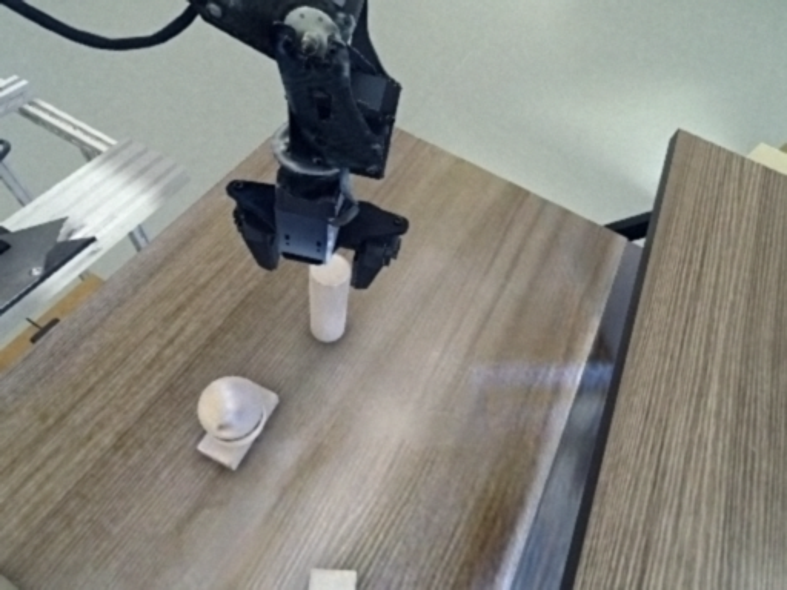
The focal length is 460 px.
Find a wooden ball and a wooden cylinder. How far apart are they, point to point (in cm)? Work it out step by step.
Wooden ball: at (223, 404), depth ≈ 29.7 cm
Wooden cylinder: at (331, 288), depth ≈ 32.5 cm
Offset across the image ≈ 10.1 cm
Depth offset = 32.5 − 29.7 = 2.8 cm
Total distance = √(offset across the image² + depth offset²) = √(10.1² + 2.8²) = 10.5 cm
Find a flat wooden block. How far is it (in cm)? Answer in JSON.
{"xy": [232, 454], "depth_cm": 32.8}
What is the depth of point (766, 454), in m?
0.256
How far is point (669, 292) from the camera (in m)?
0.307
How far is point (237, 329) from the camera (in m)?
0.395
